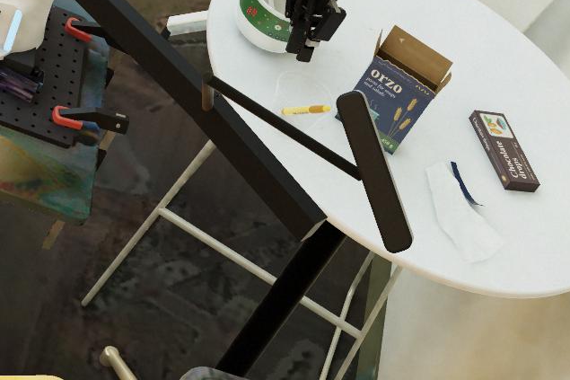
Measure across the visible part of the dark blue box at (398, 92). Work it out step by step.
Real span ≈ 10.8 cm
Edge pixels: (364, 70), (424, 110)
Apparent span = √((424 − 364)² + (110 − 70)²) = 72 px
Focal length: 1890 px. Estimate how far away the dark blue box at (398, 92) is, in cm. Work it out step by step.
Depth = focal length × real span ÷ apparent span = 1890 × 10.8 ÷ 72 = 283.5 cm
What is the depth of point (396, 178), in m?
2.849
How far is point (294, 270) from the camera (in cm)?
323.5
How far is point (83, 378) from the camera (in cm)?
372.3
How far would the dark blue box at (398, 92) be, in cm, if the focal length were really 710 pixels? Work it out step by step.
Depth = focal length × real span ÷ apparent span = 710 × 10.8 ÷ 72 = 106.5 cm
